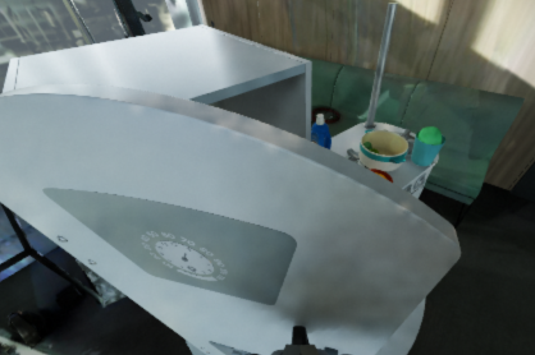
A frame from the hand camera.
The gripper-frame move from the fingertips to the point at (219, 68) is 8.0 centimeters left, 24.3 centimeters up and 4.2 centimeters forward.
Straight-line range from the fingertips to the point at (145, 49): 37.8 centimeters.
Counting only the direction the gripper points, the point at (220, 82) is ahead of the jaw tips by 1.7 centimeters.
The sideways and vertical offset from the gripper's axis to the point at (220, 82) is 7.0 centimeters left and 21.3 centimeters up.
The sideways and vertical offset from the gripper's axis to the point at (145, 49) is 19.7 centimeters left and 30.7 centimeters up.
